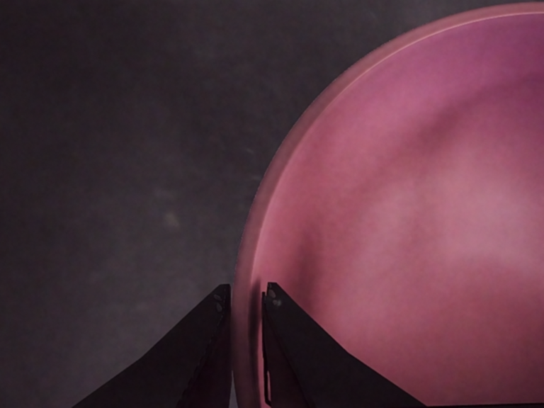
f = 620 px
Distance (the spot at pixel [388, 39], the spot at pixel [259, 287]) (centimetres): 27.4
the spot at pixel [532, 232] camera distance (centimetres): 19.3
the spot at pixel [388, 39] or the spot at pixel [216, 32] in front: spot at pixel [216, 32]
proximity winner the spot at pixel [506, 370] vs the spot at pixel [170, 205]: spot at pixel [506, 370]
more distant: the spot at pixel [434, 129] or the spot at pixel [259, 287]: spot at pixel [434, 129]
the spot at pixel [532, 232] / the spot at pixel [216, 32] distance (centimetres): 19.2
